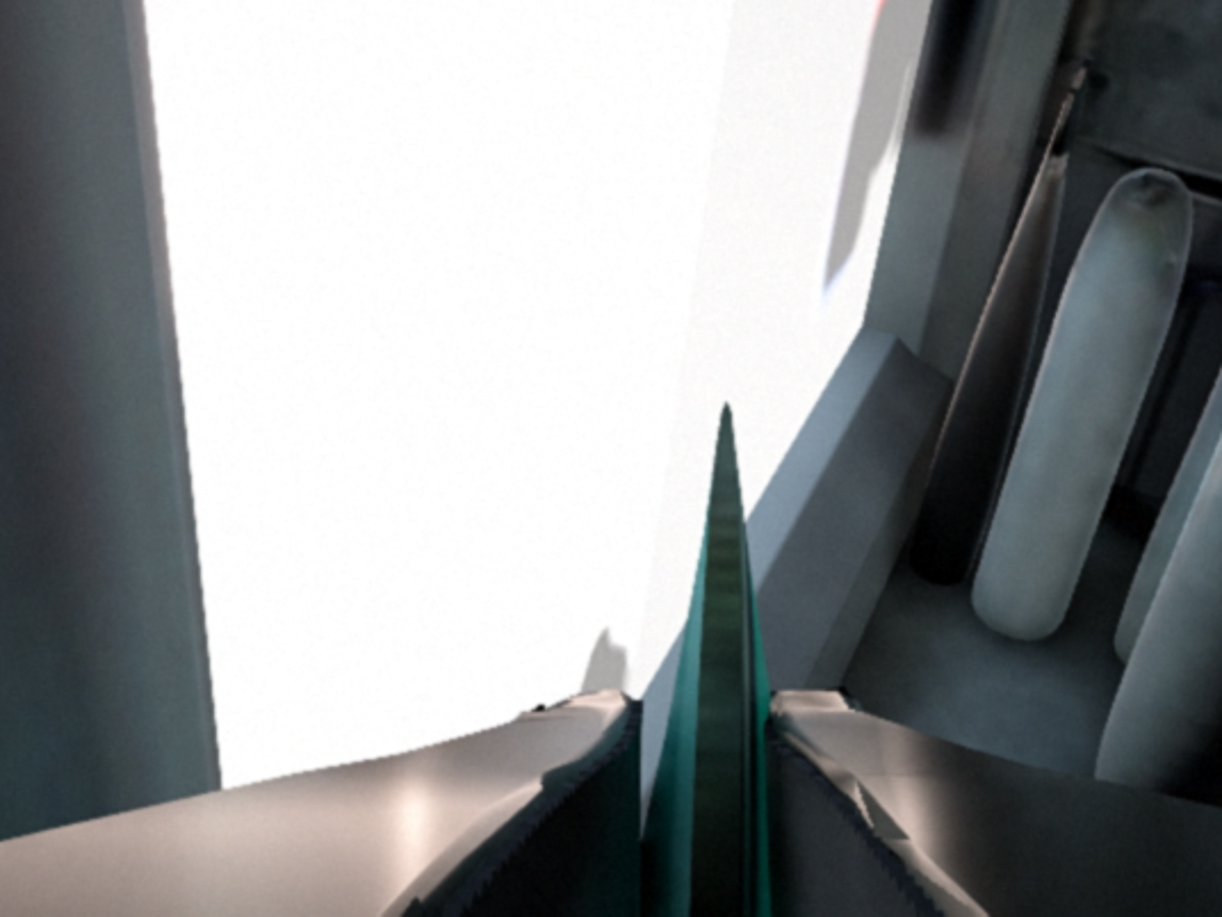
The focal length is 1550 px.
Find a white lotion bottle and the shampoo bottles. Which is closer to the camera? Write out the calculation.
White lotion bottle: at (1074, 471), depth ~ 52.3 cm
Shampoo bottles: at (1218, 696), depth ~ 46.1 cm
Compare the depths: 46.1 < 52.3
Closer: shampoo bottles
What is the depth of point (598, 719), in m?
0.073
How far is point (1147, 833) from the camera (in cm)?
4.0
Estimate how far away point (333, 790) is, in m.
0.047
